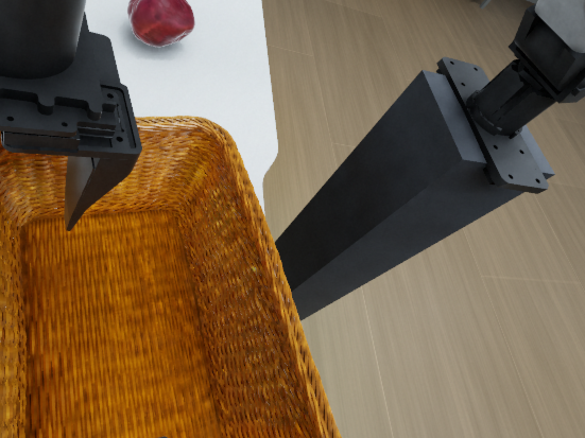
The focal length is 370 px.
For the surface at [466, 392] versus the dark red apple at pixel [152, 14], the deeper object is the surface at [466, 392].
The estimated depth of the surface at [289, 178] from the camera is one hundred forty-eight centimetres.
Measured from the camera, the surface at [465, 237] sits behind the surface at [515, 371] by twenty-six centimetres.
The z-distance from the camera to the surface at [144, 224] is thirty-two centimetres.
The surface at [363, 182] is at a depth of fifty-seven centimetres.
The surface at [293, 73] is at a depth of one hundred eighty-two centimetres.
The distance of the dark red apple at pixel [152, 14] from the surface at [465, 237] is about one hundred sixty-five centimetres.
